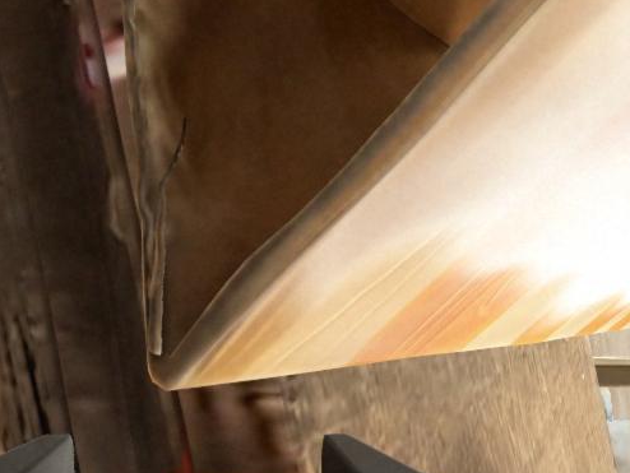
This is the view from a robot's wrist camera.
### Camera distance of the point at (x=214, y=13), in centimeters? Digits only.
17.1

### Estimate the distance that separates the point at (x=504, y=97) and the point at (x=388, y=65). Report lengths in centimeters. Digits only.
14.6

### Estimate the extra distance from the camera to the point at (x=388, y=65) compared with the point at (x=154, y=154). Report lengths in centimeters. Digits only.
11.8

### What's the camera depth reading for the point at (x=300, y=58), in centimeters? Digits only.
20.6

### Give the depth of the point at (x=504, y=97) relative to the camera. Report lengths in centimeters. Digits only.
11.6

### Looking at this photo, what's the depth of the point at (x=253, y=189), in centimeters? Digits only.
16.7

